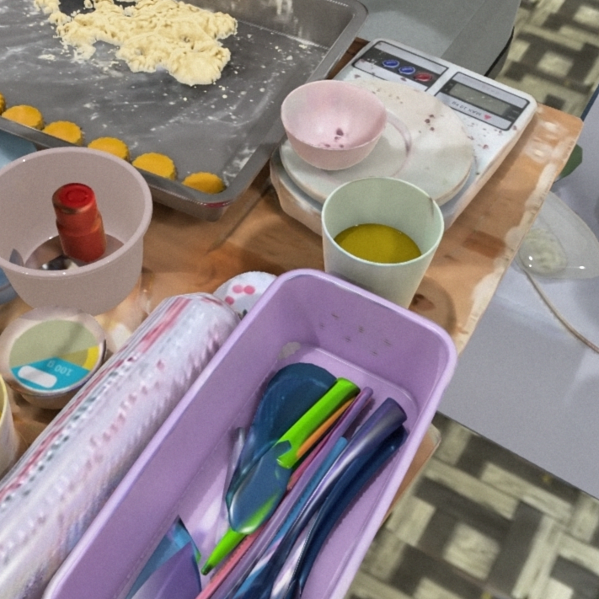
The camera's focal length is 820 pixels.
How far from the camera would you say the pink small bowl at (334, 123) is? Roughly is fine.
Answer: approx. 28 inches
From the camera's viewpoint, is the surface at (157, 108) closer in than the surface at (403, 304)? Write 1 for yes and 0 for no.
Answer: 0
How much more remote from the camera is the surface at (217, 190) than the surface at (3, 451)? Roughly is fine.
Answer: approx. 8 inches
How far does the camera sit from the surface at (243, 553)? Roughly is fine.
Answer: approx. 20 inches
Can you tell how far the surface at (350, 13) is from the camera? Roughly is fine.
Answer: approx. 32 inches
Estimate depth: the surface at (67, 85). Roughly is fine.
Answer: approx. 31 inches
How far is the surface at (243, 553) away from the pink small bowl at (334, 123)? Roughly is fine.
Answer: approx. 15 inches
